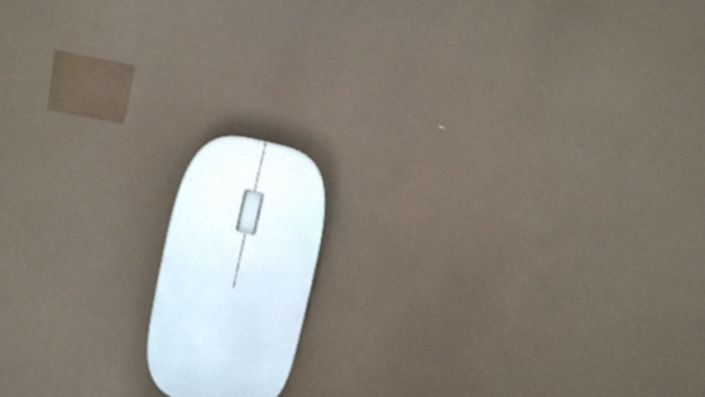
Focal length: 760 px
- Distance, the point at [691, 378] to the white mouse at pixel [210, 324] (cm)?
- Roughly 20 cm
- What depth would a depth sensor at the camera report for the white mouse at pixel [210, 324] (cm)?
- Roughly 29 cm
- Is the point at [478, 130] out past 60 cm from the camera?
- No
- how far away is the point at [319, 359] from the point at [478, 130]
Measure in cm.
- Roughly 11 cm
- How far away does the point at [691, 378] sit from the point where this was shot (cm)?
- Roughly 33 cm
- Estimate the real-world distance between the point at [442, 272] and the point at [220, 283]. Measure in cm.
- Roughly 9 cm
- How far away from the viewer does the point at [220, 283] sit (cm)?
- Roughly 28 cm
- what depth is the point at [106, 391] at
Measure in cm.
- Roughly 32 cm
